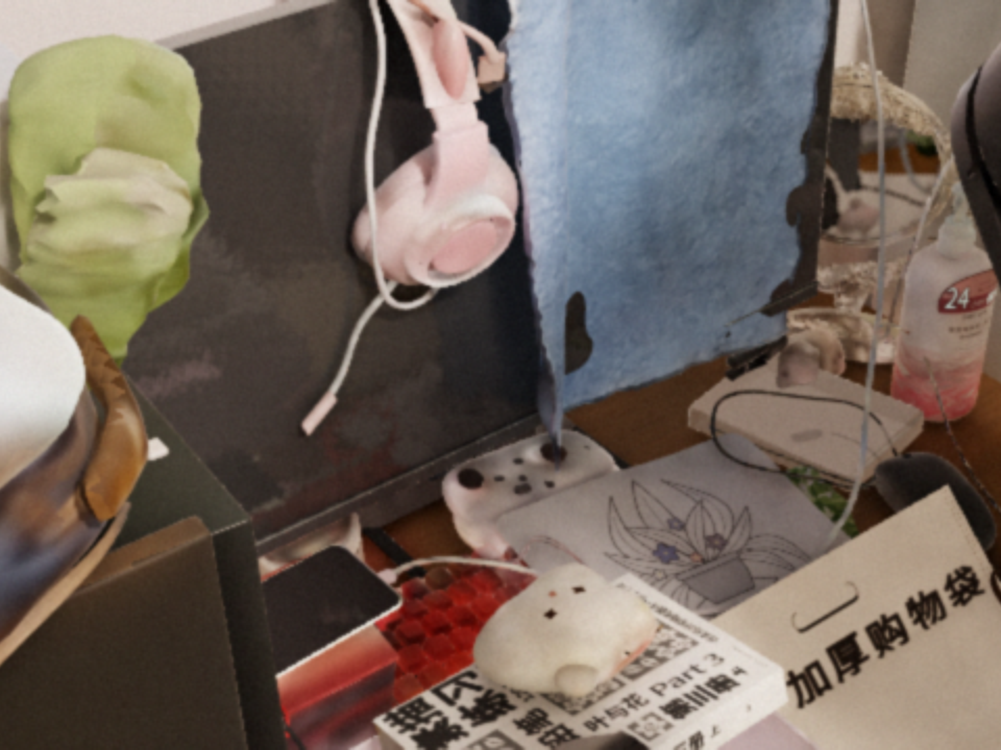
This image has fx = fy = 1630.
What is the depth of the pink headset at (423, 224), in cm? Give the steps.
True size ~ 9.1 cm
Edge pixels: (358, 214), (510, 238)
Apparent size = sqrt((510 - 358)**2 + (238 - 214)**2) = 154 px
Depth = focal length * true size / apparent size = 1630 * 9.1 / 154 = 96.3 cm
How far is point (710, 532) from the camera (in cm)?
109.9
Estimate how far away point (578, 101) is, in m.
0.98
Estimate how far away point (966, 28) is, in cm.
119.7
